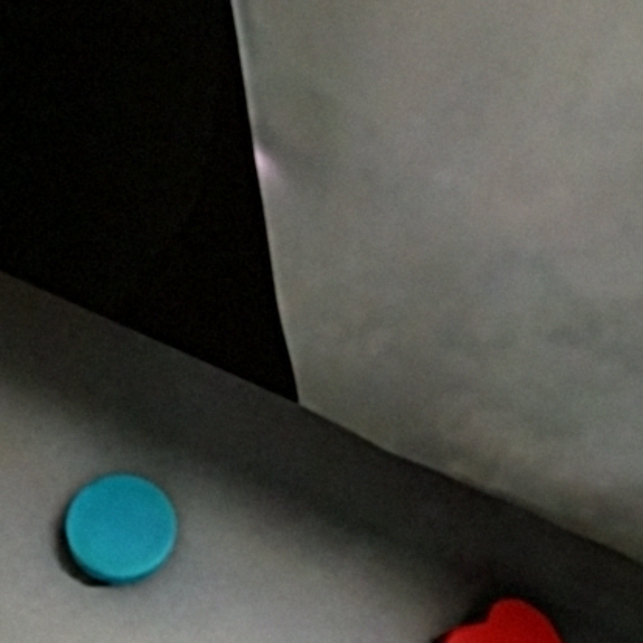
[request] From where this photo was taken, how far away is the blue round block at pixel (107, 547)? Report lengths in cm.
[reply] ~23.7 centimetres
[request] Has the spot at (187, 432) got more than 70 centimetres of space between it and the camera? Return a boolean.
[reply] false
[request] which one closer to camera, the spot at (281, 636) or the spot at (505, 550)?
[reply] the spot at (281, 636)
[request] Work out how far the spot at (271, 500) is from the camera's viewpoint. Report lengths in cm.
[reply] ~29.5 centimetres
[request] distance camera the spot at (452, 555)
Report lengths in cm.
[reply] ~30.7 centimetres
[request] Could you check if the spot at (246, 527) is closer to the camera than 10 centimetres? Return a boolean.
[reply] false
